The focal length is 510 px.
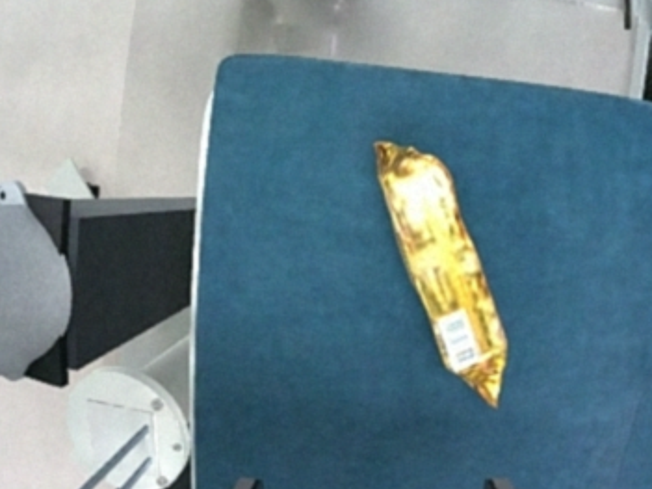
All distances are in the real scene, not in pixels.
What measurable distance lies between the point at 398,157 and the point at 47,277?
29.9 cm

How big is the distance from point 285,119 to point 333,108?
1.49 inches

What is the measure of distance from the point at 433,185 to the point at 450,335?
99 millimetres

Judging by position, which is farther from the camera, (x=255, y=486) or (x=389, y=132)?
(x=389, y=132)

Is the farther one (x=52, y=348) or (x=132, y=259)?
(x=132, y=259)

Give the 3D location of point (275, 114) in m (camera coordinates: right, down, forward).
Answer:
(-0.039, -0.099, 0.382)

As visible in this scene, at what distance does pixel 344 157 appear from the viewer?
0.380 meters

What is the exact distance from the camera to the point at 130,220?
512 mm

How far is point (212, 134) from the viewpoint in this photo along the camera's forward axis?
0.389 metres

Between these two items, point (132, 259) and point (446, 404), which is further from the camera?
point (132, 259)

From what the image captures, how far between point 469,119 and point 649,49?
2.691 ft

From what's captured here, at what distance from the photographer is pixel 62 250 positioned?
40.6cm

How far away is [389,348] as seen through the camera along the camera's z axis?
390mm

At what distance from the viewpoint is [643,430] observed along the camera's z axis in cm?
37.3

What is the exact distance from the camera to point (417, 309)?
38.5 cm

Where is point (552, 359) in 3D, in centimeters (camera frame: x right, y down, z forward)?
(18.0, 9.5, 37.7)

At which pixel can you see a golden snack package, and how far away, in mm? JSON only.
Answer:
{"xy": [422, 250], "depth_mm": 322}

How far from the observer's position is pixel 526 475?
0.388 m
